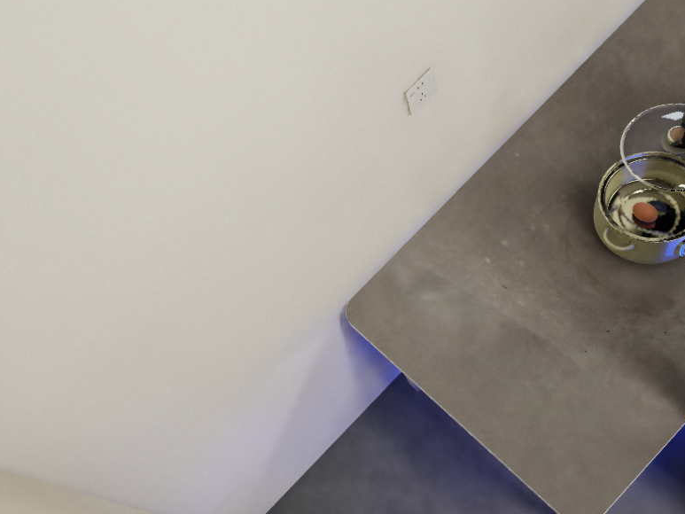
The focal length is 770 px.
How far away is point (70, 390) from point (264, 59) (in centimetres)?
70.9

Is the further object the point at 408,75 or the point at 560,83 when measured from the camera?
the point at 560,83

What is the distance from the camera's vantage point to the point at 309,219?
5.469 ft

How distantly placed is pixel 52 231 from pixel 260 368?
0.869 meters

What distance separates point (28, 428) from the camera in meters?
1.410

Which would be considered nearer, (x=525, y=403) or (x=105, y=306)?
(x=105, y=306)

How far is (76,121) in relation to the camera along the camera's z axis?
1.065 meters

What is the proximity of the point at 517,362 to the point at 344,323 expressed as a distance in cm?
48.6

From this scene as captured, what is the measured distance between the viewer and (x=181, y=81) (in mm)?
1159

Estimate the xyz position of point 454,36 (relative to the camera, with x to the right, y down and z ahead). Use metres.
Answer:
(0.234, -0.463, 1.634)

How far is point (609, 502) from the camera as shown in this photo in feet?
5.619

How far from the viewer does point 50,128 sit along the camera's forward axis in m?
1.040

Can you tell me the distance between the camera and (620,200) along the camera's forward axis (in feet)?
6.386

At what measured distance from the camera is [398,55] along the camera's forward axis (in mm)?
1529

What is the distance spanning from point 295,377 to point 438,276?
1.570 feet

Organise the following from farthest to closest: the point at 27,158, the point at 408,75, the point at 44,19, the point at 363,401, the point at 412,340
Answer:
1. the point at 363,401
2. the point at 412,340
3. the point at 408,75
4. the point at 27,158
5. the point at 44,19

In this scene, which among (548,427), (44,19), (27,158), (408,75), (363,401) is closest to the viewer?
(44,19)

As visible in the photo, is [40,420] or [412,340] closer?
[40,420]

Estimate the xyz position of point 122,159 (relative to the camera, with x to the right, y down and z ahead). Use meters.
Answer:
(-0.337, -0.149, 1.171)

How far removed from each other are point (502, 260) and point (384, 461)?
0.954 m

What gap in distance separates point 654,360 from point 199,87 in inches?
48.50

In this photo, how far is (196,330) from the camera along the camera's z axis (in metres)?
1.616

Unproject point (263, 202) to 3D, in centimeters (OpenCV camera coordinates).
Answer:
(-15.4, -10.6, 150.6)
